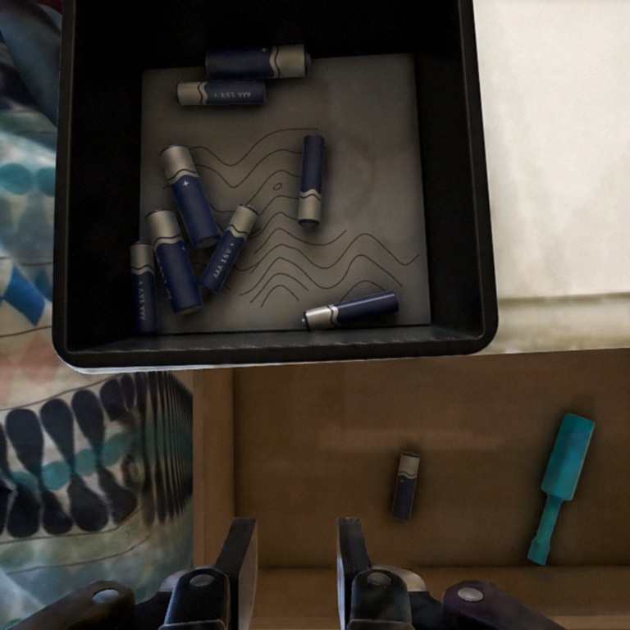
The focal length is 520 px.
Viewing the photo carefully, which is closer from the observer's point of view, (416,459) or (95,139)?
(95,139)

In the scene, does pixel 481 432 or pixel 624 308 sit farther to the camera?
pixel 481 432

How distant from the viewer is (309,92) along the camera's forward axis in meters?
0.259

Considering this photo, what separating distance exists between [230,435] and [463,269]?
26.6cm

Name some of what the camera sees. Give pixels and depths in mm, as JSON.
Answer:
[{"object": "small battery", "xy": [242, 225], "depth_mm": 242}, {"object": "large battery", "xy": [183, 167], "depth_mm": 243}]

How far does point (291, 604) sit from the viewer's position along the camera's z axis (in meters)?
0.341

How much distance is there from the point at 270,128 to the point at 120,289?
107 mm

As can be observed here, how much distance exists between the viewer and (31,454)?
1.044 feet

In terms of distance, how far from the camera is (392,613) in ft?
0.334

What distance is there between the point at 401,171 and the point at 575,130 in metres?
0.089

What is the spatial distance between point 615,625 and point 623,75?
30.8 cm

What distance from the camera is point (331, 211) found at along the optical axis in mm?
251

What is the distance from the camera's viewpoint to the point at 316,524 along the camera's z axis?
410mm

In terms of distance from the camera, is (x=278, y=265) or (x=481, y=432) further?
(x=481, y=432)

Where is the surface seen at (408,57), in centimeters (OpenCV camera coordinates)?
(4.6, -12.8, 25.9)

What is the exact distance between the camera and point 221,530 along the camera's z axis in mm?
376

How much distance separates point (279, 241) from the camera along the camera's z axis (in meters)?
0.251

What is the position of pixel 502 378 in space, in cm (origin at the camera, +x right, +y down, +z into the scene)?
(14.9, 5.0, 41.4)
